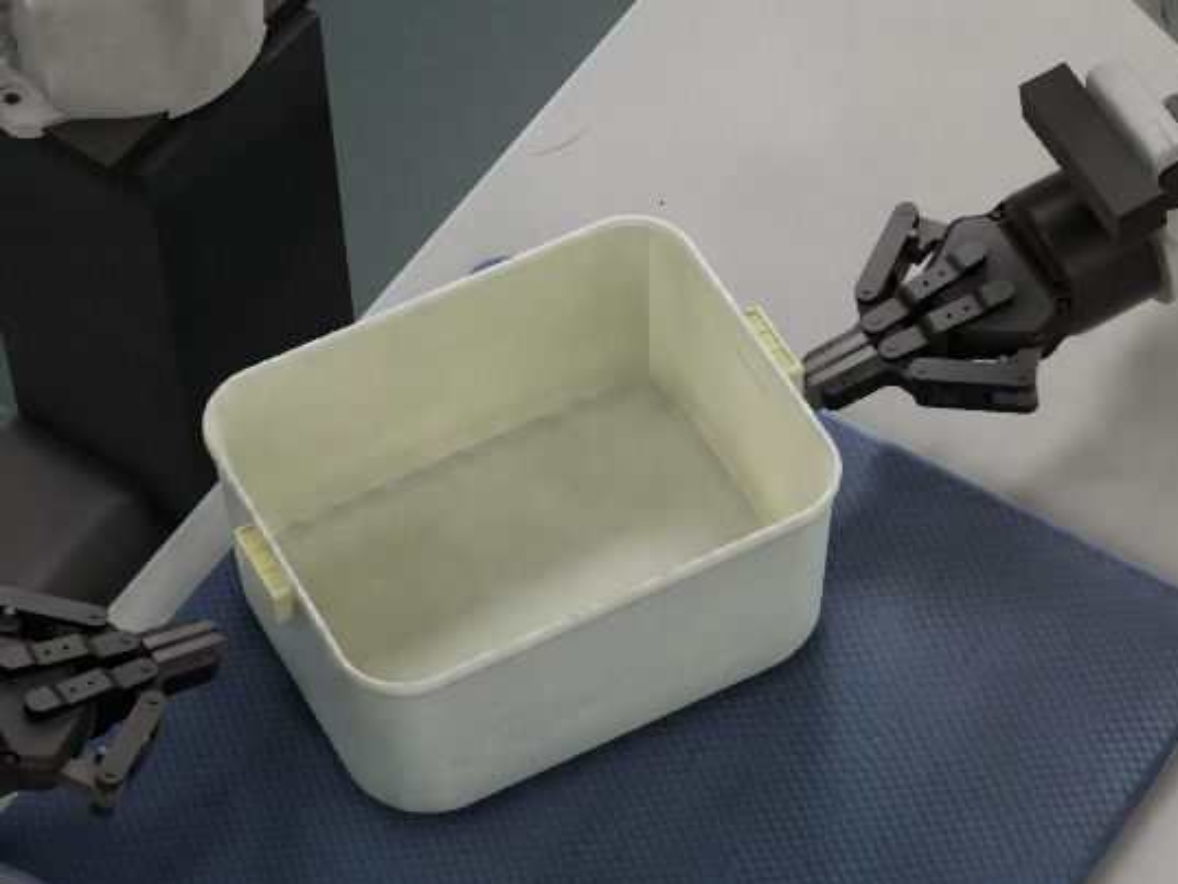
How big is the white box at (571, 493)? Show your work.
Physical size ≈ 26.8 cm
Edges: (263, 627), (802, 394)
Apparent size = sqrt((802 - 263)^2 + (627 - 394)^2) = 587 px
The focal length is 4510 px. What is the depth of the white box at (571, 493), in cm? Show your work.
Distance from the camera = focal length * physical size / apparent size = 4510 * 26.8 / 587 = 205.9 cm
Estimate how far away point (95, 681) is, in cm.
198.3
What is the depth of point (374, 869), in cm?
203.2
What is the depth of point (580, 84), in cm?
233.8
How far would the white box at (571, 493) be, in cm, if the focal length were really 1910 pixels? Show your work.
Distance from the camera = focal length * physical size / apparent size = 1910 * 26.8 / 587 = 87.2 cm
